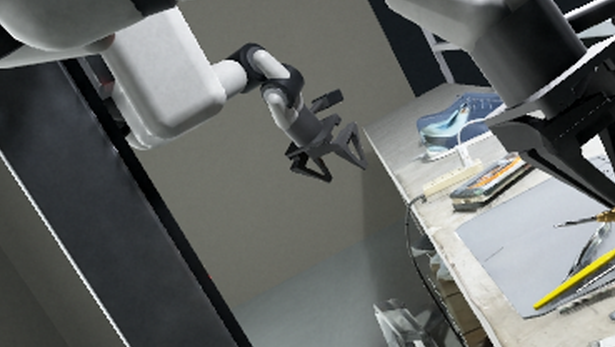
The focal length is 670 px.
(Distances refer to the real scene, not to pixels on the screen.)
Measure the spot at column 437, row 226 to the spot at column 297, row 169, straight line. Round it.
0.27 meters

How much distance separates the camera from the spot at column 599, row 246? Round it.
0.67 meters

Estimate the distance between the camera and the spot at column 175, row 59. Round it.
0.72 meters

distance from the spot at column 69, row 142 to the spot at column 599, row 246? Round it.
0.56 meters

Range to the spot at column 550, row 22? Round it.
0.38 meters

Distance from the spot at column 550, row 22 to the spot at column 470, row 186? Round it.
0.67 meters

whether the spot at column 69, row 142 is farther from the viewer than the spot at column 470, row 186
nope

Depth of the spot at column 437, row 226 from the viewer? Round it.
1.02 meters

